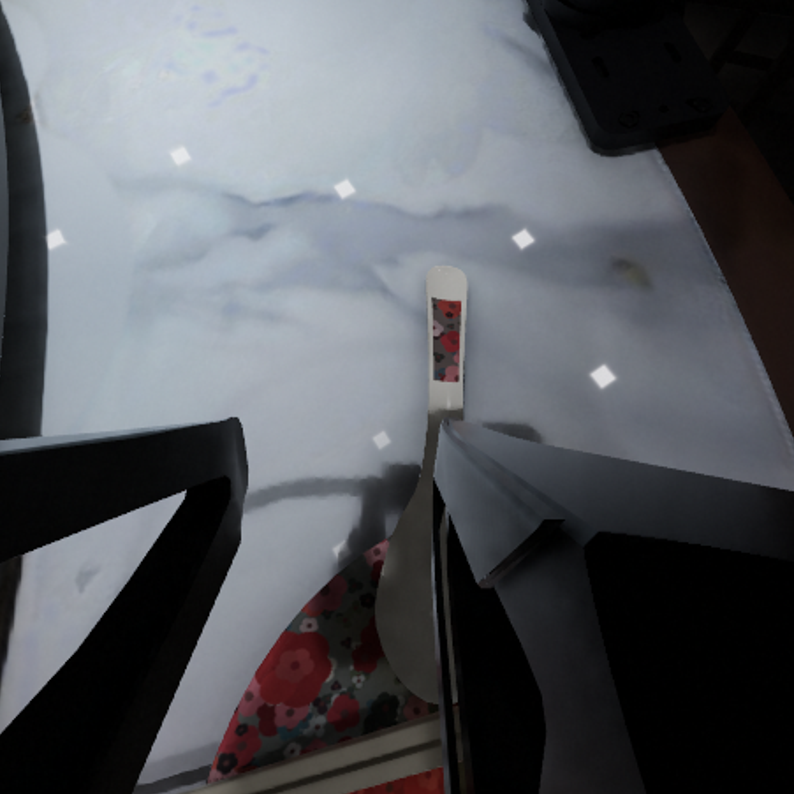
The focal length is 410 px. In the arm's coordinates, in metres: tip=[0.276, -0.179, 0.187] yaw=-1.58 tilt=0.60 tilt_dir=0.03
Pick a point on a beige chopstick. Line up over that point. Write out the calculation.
Beige chopstick: at (386, 770)
Spot straight below the gripper: (389, 471)
Error right in the image ~ 0.004 m
Error up in the image ~ -0.084 m
Image right, in the arm's axes = (cos(yaw), sin(yaw)) = (cos(-1.58), sin(-1.58)) = (-0.009, -1.000)
Image up, in the arm's axes = (-sin(yaw), cos(yaw)) = (1.000, -0.009)
Move = error right * image right + error up * image up = 0.004 * (-0.009, -1.000) + (-0.084) * (1.000, -0.009) = (-0.084, -0.003) m
New position = tip + move = (0.276, -0.179) + (-0.084, -0.003) = (0.192, -0.182) m
Length of the move = sqrt((-0.084)**2 + (-0.003)**2) = 0.084 m
Already lined up (within 0.02 m)? 0.084 >= 0.02, so no
